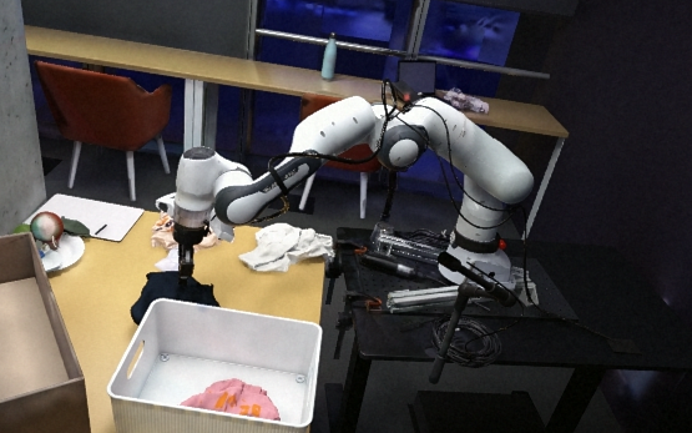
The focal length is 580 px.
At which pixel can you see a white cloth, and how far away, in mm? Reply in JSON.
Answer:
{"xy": [292, 242], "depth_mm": 1761}

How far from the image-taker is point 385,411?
7.415 feet

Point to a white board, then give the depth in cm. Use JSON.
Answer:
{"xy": [100, 214], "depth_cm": 179.7}

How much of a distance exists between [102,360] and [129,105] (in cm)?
195.5

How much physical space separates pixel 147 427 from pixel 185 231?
46.1 cm

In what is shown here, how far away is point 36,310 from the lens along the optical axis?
118.4 centimetres

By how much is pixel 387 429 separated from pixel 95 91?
215.0 cm

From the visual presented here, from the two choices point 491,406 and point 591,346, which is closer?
point 591,346

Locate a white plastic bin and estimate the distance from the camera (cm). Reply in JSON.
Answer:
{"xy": [253, 346], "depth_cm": 131.4}

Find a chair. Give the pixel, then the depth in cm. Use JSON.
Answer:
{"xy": [82, 99], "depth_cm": 294.2}

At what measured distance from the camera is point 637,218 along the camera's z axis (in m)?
2.505

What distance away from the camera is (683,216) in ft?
7.295

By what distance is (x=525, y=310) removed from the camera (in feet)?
5.414

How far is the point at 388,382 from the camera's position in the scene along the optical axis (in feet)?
7.868

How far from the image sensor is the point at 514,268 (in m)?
1.757

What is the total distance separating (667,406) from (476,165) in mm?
1383

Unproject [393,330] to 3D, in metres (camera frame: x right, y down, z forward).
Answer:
(0.123, 0.297, 1.502)

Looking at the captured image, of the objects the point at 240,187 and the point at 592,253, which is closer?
the point at 240,187

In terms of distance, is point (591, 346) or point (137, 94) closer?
point (591, 346)

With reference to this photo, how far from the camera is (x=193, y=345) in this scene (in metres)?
1.320

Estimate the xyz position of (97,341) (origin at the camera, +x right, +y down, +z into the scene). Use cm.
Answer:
(-59.1, 29.7, 133.8)
